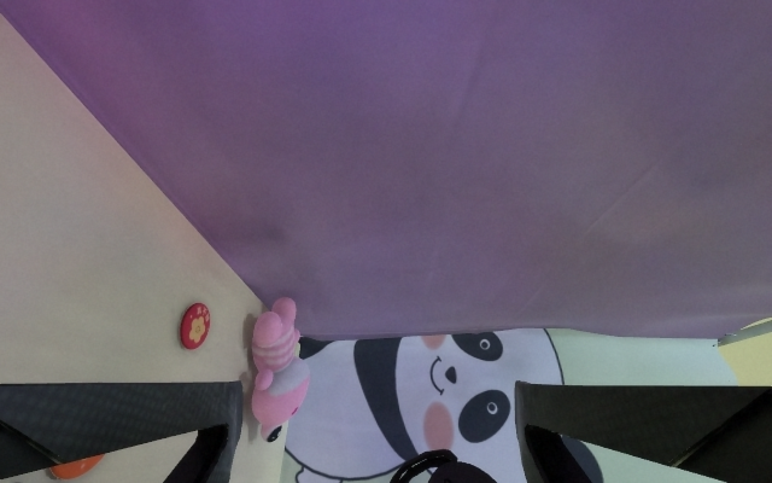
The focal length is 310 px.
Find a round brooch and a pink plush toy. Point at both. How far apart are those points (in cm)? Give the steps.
Round brooch: pixel (197, 312), depth ≈ 34.3 cm
Pink plush toy: pixel (275, 362), depth ≈ 49.1 cm
Difference in the image plane ≈ 11.9 cm
Depth difference = 49.1 - 34.3 = 14.8 cm
Distance = √(difference in the image plane² + depth difference²) = √(11.9² + 14.8²) = 19.0 cm
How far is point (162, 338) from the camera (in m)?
0.300
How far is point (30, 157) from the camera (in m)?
0.188
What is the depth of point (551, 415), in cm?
6.2
